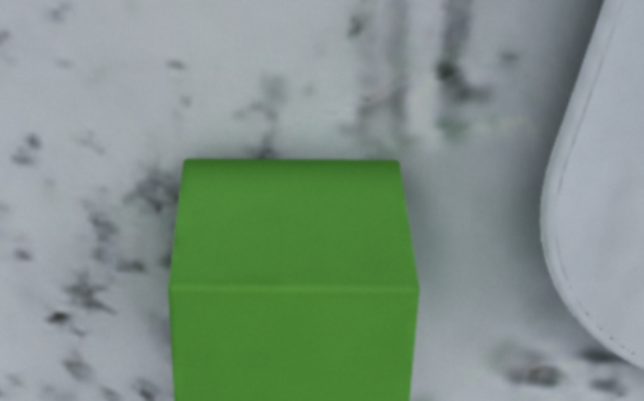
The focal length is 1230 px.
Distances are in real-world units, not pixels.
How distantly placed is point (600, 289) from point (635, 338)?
1.0cm

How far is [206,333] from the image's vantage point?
165mm

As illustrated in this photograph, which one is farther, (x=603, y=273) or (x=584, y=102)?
(x=603, y=273)

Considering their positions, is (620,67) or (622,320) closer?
(620,67)

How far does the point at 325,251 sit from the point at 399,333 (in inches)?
0.59

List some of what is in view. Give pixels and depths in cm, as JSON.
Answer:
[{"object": "green cube", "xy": [338, 318], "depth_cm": 16.5}]

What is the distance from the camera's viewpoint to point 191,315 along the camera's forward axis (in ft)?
0.54

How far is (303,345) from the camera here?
16.7 cm

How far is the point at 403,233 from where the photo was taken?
0.567 feet

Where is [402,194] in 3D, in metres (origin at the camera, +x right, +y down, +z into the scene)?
(0.012, -0.001, 0.181)

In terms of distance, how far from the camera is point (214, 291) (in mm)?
162

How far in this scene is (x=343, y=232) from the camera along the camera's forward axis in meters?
0.17

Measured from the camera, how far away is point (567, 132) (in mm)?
164

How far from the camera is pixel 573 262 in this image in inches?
7.01

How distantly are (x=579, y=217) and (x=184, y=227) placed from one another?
0.06 meters

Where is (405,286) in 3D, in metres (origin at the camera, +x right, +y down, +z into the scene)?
(0.011, 0.011, 0.163)

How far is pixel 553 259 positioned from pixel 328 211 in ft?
0.11
